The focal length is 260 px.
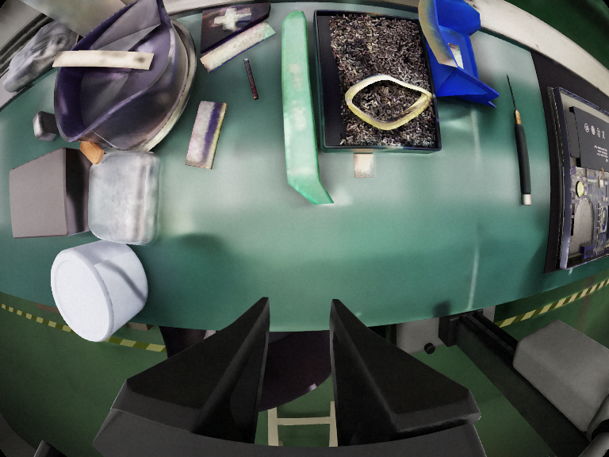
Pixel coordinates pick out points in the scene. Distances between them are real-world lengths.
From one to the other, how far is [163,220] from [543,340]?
72.6 centimetres

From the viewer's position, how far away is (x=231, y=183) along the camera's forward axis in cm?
22.1

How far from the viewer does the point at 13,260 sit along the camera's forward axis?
9.09 inches

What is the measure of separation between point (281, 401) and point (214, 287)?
470 mm

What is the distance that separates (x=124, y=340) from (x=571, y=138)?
175.7 centimetres

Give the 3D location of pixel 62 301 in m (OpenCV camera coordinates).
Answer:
(-0.237, 0.071, 0.167)

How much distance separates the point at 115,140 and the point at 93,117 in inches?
1.62

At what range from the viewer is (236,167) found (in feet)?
0.718

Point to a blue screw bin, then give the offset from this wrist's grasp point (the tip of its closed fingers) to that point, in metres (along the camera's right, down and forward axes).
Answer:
(451,18), offset (0.158, -0.259, 0.067)

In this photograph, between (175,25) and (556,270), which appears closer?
(175,25)

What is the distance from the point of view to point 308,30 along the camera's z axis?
20.0cm

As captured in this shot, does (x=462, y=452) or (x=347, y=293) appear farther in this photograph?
(x=347, y=293)

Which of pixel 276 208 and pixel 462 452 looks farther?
pixel 276 208

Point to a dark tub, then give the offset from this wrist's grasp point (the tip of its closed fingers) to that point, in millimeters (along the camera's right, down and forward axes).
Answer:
(110, 71), offset (-188, -190, 58)

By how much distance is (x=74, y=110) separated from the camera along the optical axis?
16.3cm

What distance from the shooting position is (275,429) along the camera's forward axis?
0.956 metres

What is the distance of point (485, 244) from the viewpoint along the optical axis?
230 mm

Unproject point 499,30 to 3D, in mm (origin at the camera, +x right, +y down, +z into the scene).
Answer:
(238, -242, 185)

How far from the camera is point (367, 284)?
0.769 feet
